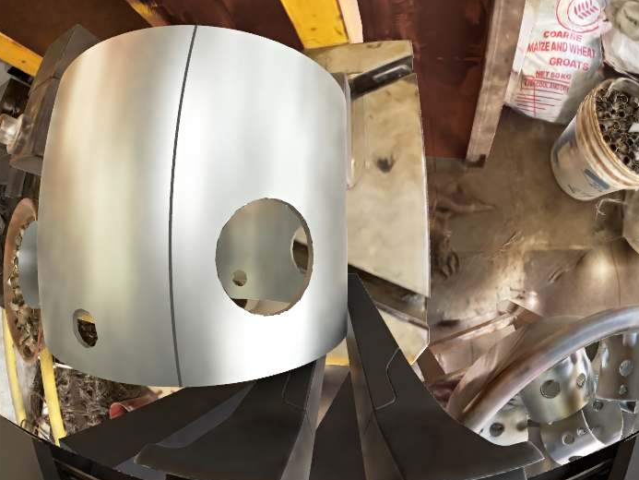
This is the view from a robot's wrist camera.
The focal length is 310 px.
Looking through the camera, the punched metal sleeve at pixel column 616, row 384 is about 7.7 inches away.
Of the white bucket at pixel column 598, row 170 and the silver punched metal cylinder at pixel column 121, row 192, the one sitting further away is the white bucket.
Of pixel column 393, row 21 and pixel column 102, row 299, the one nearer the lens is pixel column 102, row 299.
